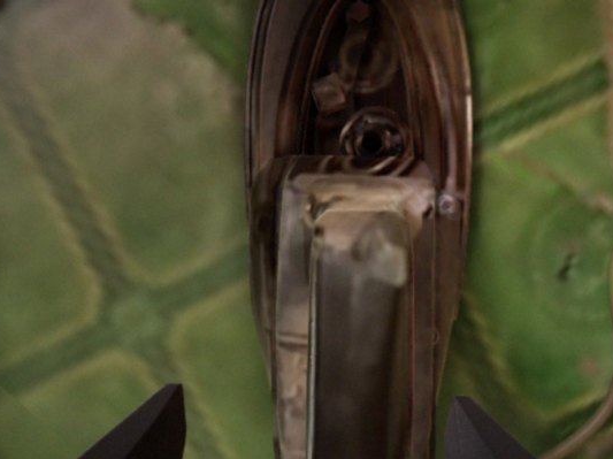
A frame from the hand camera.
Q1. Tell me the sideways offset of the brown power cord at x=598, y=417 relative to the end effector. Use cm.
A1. Roughly 13.3 cm to the right.

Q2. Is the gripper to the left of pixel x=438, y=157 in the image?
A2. Yes.

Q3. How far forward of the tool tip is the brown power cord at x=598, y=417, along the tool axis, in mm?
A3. It's 118 mm.

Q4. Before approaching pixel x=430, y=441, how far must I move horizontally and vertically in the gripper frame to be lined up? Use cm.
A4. Move 4.5 cm to the right and 9.9 cm down.

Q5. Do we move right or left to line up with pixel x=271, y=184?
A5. My answer: left.

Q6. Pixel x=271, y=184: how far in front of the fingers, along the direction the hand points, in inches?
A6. 5.3 in ahead.

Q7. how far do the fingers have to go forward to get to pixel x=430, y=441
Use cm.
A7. 8.4 cm.

